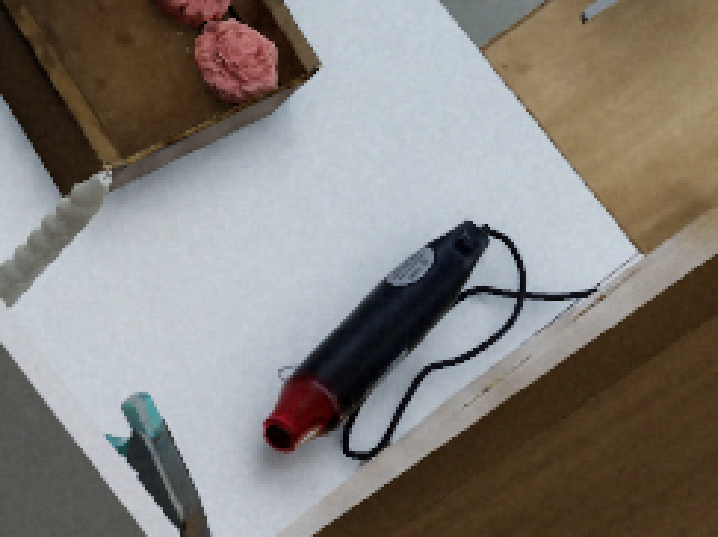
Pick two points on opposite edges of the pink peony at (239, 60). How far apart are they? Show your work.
Physical size ≈ 5.3 cm
Opposite edges: (195, 60), (277, 60)
Size in the image = 277 − 195 = 82 px
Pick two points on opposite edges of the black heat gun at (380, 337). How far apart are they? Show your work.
Physical size ≈ 4.4 cm
Opposite edges: (353, 310), (403, 359)
Size in the image = √((403 − 353)² + (359 − 310)²) = 70 px
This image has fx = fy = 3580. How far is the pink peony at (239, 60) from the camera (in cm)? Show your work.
Depth = focal length × physical size / size in the image = 3580 × 5.3 / 82 = 231.4 cm
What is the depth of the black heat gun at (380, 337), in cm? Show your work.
Depth = focal length × physical size / size in the image = 3580 × 4.4 / 70 = 225.0 cm
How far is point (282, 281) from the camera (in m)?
2.28
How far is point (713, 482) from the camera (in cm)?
152.7
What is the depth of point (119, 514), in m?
1.88
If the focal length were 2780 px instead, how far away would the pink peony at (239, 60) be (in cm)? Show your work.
Depth = focal length × physical size / size in the image = 2780 × 5.3 / 82 = 179.7 cm
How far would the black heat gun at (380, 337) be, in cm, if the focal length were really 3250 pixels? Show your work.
Depth = focal length × physical size / size in the image = 3250 × 4.4 / 70 = 204.3 cm
